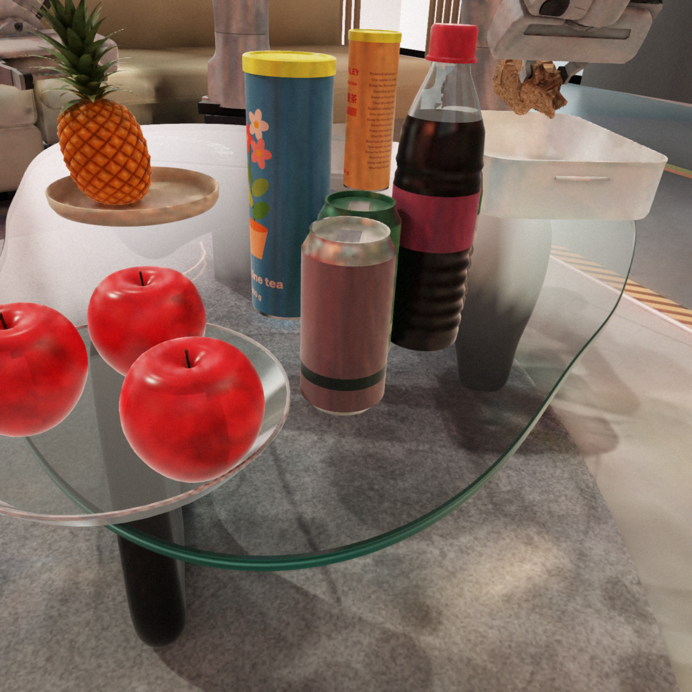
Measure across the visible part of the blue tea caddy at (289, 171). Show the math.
Physical span ~ 20.4 cm
Endpoints: (289, 50), (289, 320)
Span in the image = 320 - 50 = 270 px
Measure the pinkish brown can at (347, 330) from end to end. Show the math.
Physical span ~ 12.6 cm
Endpoints: (346, 415), (349, 216)
Span in the image = sqrt((349 - 346)**2 + (415 - 216)**2) = 199 px
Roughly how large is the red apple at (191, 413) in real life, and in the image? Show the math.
Physical span ~ 7.7 cm
Endpoints: (191, 336), (191, 482)
Span in the image = 482 - 336 = 146 px
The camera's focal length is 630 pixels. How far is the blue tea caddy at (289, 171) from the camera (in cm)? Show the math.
Depth = focal length * physical span / span in the image = 630 * 20.4 / 270 = 47.6 cm
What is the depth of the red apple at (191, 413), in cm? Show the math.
Depth = focal length * physical span / span in the image = 630 * 7.7 / 146 = 33.2 cm
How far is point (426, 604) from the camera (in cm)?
74.6
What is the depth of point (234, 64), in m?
1.281
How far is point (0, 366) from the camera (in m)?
0.332
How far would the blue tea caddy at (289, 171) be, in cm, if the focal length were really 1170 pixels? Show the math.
Depth = focal length * physical span / span in the image = 1170 * 20.4 / 270 = 88.4 cm
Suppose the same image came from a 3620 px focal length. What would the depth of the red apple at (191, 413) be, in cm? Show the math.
Depth = focal length * physical span / span in the image = 3620 * 7.7 / 146 = 190.9 cm
